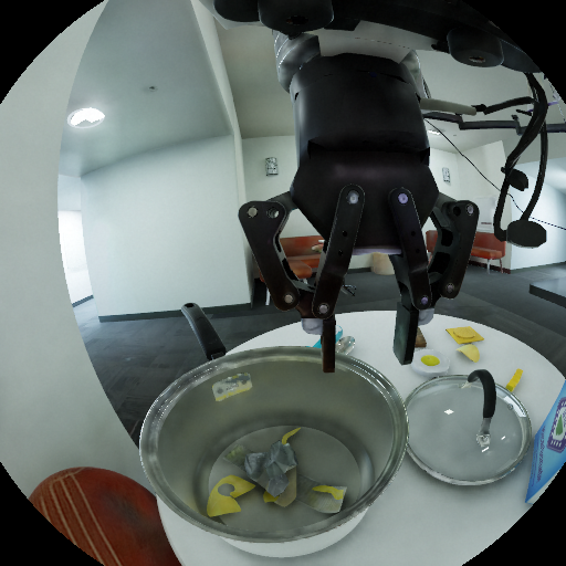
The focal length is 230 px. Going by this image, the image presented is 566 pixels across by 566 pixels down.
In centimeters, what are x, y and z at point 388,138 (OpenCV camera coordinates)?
(4.5, -6.2, 7.8)

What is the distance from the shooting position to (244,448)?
0.190 metres

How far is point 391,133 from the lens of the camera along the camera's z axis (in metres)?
0.074

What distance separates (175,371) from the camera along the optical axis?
60.32 inches

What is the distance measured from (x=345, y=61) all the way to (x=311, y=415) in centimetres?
29.0

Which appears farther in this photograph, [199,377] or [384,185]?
[199,377]

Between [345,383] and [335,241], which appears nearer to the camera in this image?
[335,241]

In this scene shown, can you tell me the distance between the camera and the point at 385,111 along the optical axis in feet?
0.230

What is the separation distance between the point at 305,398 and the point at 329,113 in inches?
9.46

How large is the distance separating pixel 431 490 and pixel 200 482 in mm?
205

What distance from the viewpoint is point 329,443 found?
0.190 meters

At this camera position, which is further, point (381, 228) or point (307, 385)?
point (307, 385)

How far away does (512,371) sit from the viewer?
0.204 m

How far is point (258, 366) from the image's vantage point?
8.44 inches

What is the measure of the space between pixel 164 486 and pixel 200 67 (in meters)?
1.920

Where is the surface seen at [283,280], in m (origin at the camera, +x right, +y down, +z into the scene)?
(0.000, -0.001, 0.116)

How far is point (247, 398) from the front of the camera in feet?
0.715
